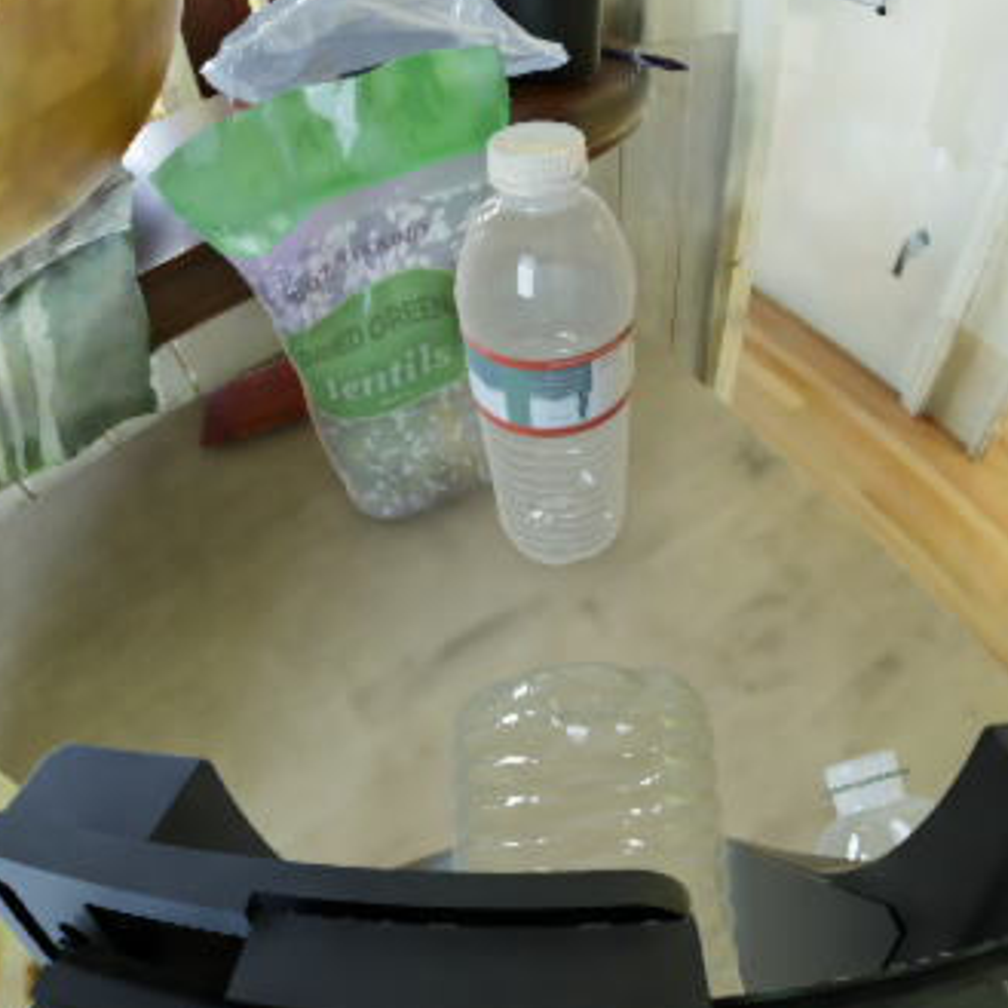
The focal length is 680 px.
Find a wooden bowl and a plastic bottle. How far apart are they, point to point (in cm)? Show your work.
Wooden bowl: at (68, 56), depth ≈ 16.8 cm
Plastic bottle: at (559, 280), depth ≈ 19.0 cm
Gap across the image ≈ 22.6 cm
Depth gap = 19.0 - 16.8 = 2.2 cm
Straight-line distance = sqrt(gap across the image^2 + depth gap^2) = sqrt(22.6^2 + 2.2^2) = 22.7 cm
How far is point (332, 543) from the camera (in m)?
0.337
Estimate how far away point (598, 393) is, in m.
0.229
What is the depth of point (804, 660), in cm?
29.2
